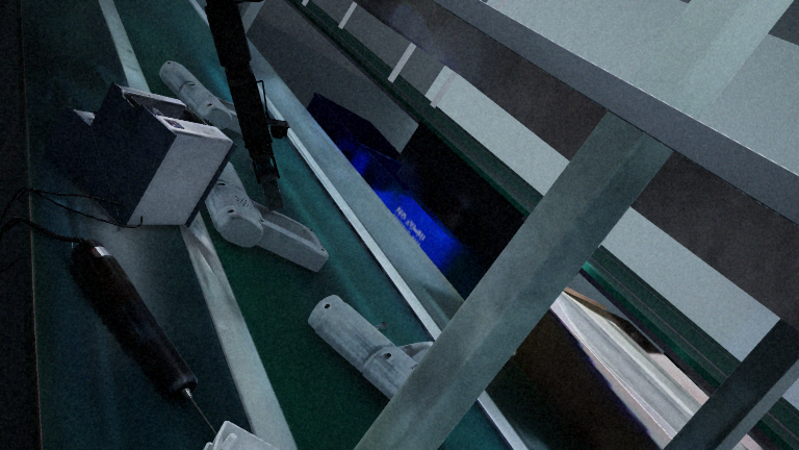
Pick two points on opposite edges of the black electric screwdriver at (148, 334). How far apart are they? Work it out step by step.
True size ~ 3.4 cm
Edge pixels: (131, 346), (161, 326)
Size in pixels = sqrt((161 - 131)**2 + (346 - 326)**2) = 36 px
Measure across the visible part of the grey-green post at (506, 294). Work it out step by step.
True size ~ 5.5 cm
Edge pixels: (483, 276), (539, 320)
Size in pixels = sqrt((539 - 483)**2 + (320 - 276)**2) = 71 px
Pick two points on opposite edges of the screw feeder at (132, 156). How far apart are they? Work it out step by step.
True size ~ 22.6 cm
Edge pixels: (50, 137), (219, 177)
Size in pixels = sqrt((219 - 50)**2 + (177 - 137)**2) = 174 px
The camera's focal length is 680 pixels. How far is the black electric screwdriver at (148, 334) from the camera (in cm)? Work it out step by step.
Distance = focal length * true size / size in pixels = 680 * 3.4 / 36 = 64.2 cm
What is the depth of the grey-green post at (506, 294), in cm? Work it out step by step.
Distance = focal length * true size / size in pixels = 680 * 5.5 / 71 = 52.7 cm
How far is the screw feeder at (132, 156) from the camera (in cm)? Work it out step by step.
Distance = focal length * true size / size in pixels = 680 * 22.6 / 174 = 88.3 cm
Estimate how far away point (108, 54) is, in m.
1.49
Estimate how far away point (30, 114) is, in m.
1.01
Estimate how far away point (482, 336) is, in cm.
51.7
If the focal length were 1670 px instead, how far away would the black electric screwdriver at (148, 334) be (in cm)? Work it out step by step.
Distance = focal length * true size / size in pixels = 1670 * 3.4 / 36 = 157.7 cm
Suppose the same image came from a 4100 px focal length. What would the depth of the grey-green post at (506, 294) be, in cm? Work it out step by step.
Distance = focal length * true size / size in pixels = 4100 * 5.5 / 71 = 317.6 cm
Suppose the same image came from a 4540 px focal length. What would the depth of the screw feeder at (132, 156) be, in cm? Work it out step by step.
Distance = focal length * true size / size in pixels = 4540 * 22.6 / 174 = 589.7 cm
